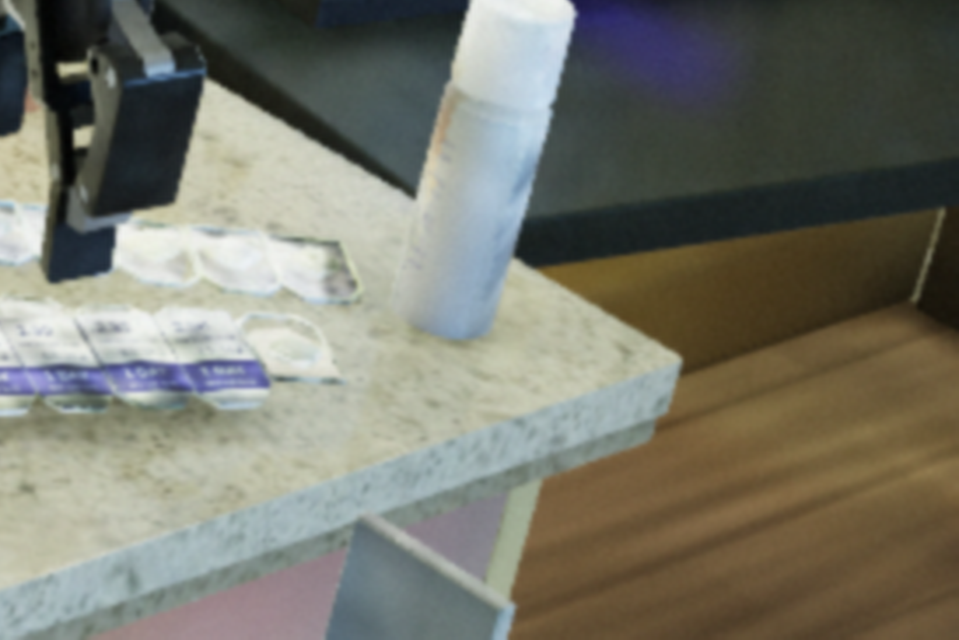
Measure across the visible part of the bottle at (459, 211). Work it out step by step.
Physical size ≈ 3.4 cm
Edge pixels: (416, 200), (517, 227)
Size in pixels = √((517 − 416)² + (227 − 200)²) = 105 px
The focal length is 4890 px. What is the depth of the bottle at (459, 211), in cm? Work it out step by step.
Depth = focal length × physical size / size in pixels = 4890 × 3.4 / 105 = 158.3 cm
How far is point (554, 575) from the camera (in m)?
3.273
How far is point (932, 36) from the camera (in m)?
1.959
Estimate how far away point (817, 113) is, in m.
1.867
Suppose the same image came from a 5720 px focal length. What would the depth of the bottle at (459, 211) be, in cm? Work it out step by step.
Depth = focal length × physical size / size in pixels = 5720 × 3.4 / 105 = 185.2 cm
